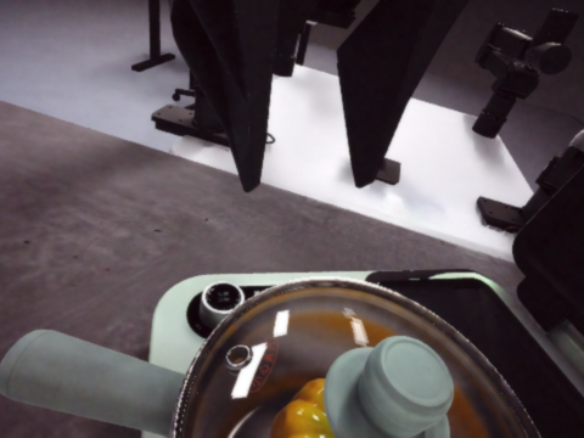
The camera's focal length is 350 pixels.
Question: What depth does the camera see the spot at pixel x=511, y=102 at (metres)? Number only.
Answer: 0.888

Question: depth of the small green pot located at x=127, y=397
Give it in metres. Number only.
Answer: 0.154

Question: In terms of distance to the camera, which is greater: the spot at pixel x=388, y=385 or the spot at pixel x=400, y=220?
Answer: spot at pixel x=400, y=220

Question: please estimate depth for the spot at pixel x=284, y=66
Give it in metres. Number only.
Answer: 0.970

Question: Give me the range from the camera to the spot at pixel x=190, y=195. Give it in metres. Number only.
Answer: 0.484

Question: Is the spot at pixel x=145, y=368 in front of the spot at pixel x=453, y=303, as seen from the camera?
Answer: Yes

